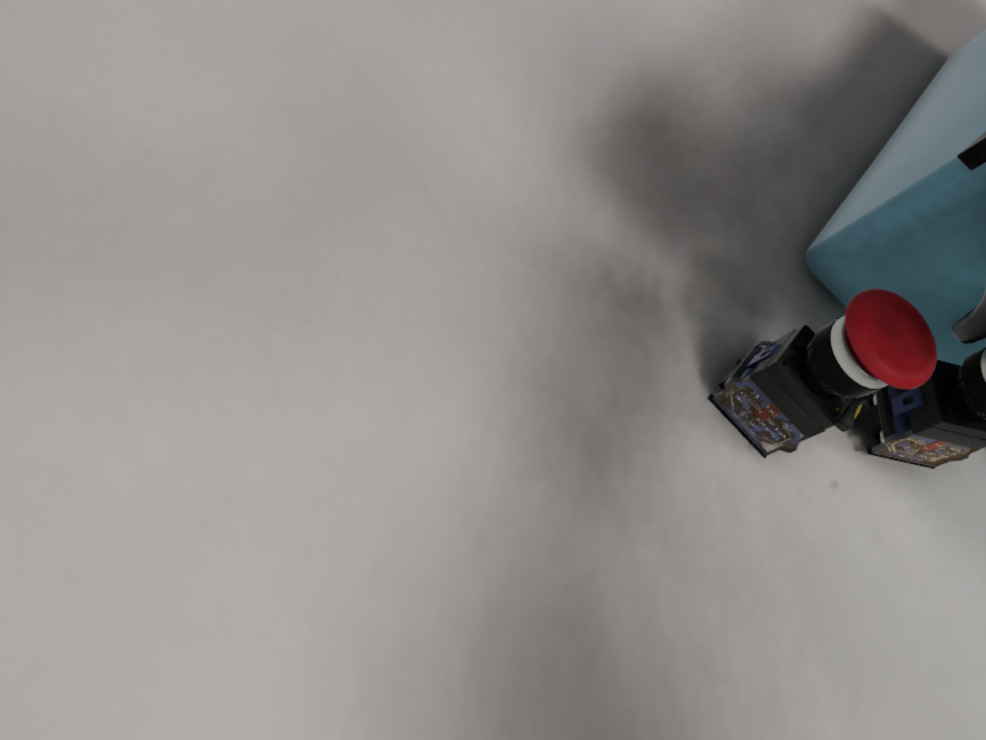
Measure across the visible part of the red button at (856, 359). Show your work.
Actual span ≈ 8.1 cm
Edge pixels: (730, 422), (927, 325)
Span in pixels = sqrt((927 - 730)^2 + (422 - 325)^2) = 220 px
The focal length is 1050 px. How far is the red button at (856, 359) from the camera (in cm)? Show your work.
Depth = focal length * actual span / span in pixels = 1050 * 8.1 / 220 = 38.7 cm
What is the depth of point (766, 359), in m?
0.408
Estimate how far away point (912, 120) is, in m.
0.536
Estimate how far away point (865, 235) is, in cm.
45.0
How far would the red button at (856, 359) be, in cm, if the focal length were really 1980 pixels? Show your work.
Depth = focal length * actual span / span in pixels = 1980 * 8.1 / 220 = 72.9 cm
